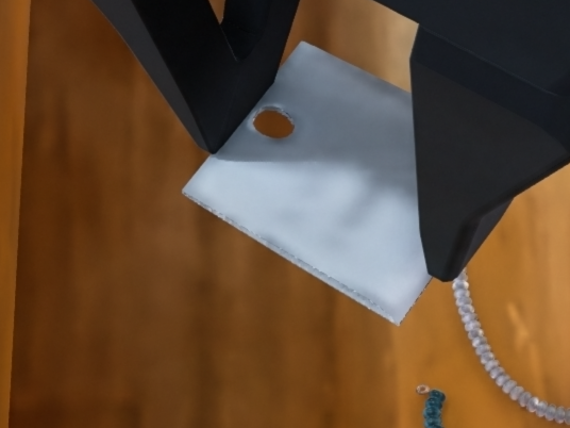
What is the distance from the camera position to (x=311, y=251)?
25.8 cm

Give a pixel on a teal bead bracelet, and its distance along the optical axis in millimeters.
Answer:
[433,402], 475 millimeters

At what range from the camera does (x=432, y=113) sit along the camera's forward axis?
199mm

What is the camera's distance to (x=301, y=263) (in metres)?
0.259

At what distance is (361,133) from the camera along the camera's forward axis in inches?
10.57

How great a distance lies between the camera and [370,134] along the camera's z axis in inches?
10.56

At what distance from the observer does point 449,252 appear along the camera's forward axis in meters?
0.242

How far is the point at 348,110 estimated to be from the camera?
0.888ft
